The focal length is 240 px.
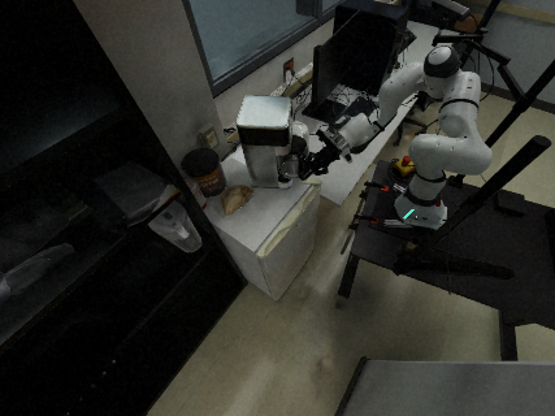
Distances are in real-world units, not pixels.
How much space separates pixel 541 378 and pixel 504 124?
2.922 ft

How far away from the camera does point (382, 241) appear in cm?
100.9

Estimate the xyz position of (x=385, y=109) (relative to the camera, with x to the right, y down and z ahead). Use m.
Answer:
(0.460, -0.410, 0.960)

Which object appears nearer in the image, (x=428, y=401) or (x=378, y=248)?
(x=428, y=401)

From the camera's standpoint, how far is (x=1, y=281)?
23.85 inches

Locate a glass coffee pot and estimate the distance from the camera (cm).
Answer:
[299, 154], 100.0 cm

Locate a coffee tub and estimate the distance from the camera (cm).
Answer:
(207, 186), 110.5 cm

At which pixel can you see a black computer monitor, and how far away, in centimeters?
(328, 56), 124.8 centimeters

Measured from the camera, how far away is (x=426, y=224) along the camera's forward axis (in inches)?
38.59

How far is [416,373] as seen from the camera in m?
0.755

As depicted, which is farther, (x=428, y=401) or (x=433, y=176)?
(x=433, y=176)

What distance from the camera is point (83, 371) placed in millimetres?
903

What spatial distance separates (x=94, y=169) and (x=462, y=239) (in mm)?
1441

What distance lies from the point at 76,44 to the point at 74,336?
0.855 metres

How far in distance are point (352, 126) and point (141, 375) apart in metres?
1.794

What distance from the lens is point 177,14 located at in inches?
33.08

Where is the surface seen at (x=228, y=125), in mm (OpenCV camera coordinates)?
(-274, -484, 1439)

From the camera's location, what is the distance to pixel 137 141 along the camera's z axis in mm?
785

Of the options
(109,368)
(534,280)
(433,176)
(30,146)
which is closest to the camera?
(30,146)

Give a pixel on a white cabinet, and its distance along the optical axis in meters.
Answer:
[280, 247], 1.103 meters

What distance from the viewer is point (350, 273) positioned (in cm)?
166.5
